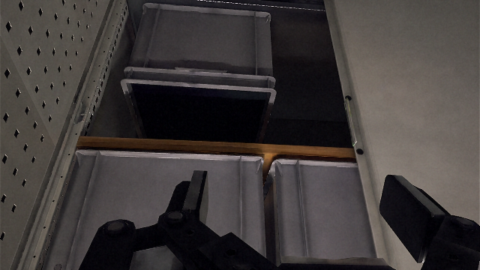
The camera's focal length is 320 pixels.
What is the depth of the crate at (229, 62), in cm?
83.1
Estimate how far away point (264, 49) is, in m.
0.916
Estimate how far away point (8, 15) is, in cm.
36.5
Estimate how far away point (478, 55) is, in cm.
87.5
